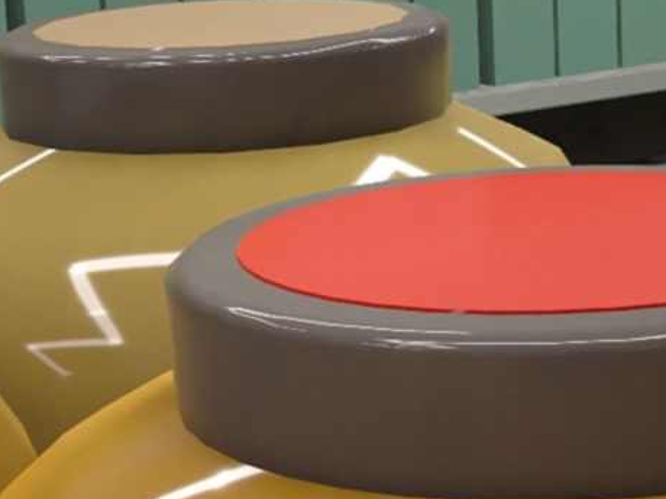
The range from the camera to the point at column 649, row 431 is 19.6 cm.
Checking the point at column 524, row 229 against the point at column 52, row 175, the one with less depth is the point at column 524, row 229.
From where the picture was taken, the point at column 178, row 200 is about 34.8 cm away.
